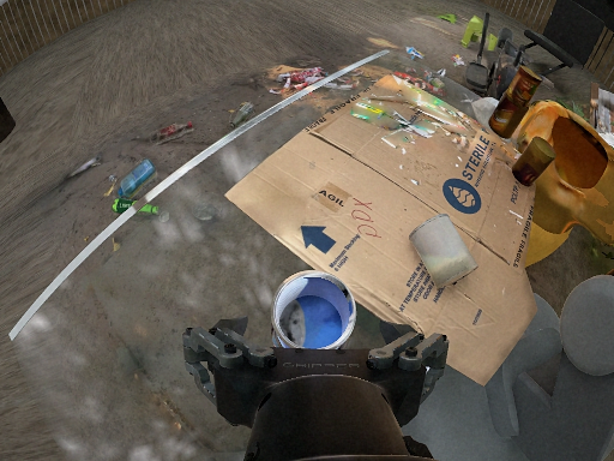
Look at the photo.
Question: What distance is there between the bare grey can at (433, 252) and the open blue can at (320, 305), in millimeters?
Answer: 199 millimeters

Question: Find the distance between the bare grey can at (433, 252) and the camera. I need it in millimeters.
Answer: 379 millimeters

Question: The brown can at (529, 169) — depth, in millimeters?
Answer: 500 millimeters

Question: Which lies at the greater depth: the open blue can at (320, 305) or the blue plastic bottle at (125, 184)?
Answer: the blue plastic bottle

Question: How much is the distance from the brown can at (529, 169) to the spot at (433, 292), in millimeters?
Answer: 405 millimeters

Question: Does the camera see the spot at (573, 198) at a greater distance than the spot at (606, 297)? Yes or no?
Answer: yes

